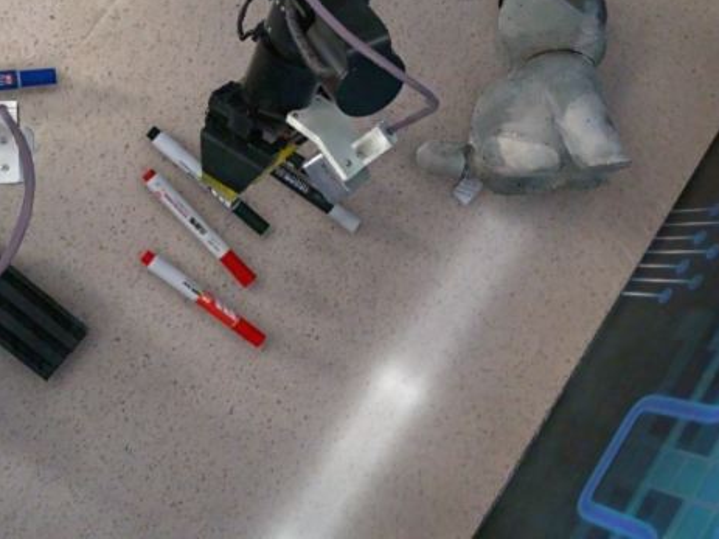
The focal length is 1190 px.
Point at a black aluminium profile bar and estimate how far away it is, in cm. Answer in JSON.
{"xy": [17, 300], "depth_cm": 106.7}
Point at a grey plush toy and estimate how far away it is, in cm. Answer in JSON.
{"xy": [575, 137], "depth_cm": 115.6}
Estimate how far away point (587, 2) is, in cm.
118.5
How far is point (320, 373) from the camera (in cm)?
117.7
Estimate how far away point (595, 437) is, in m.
1.15
